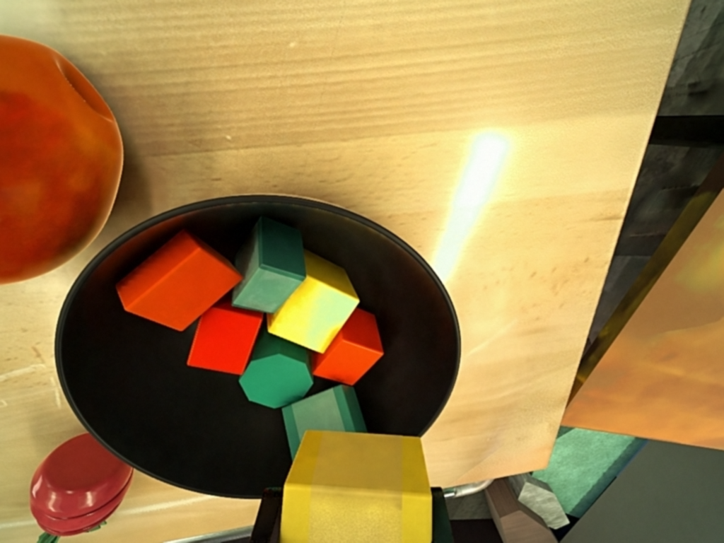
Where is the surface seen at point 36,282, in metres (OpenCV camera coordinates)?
(-0.178, 0.006, 0.173)

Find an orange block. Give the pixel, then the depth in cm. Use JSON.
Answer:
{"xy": [191, 261], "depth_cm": 12.4}

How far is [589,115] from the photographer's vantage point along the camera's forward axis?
0.174m

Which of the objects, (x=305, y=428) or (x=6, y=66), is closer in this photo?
(x=6, y=66)

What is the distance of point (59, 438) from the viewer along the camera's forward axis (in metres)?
0.222

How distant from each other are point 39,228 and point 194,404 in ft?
0.403

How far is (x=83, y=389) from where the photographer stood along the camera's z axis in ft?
0.445

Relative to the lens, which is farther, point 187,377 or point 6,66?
point 187,377

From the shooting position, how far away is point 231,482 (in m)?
0.176

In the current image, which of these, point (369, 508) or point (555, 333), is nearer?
point (369, 508)

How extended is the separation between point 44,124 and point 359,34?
12.5 centimetres

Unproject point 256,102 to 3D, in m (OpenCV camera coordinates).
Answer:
(-0.050, -0.080, 0.150)

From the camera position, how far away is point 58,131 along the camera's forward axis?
0.105 m

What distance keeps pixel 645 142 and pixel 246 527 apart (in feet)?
1.568

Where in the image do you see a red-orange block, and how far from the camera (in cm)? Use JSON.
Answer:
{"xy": [348, 358], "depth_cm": 17.3}

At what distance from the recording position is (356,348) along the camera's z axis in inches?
6.65

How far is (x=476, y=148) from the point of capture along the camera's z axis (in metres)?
0.174

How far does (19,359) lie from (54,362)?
1.8 cm

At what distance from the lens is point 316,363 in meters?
0.178

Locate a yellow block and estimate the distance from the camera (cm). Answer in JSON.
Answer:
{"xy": [319, 294], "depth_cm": 15.8}
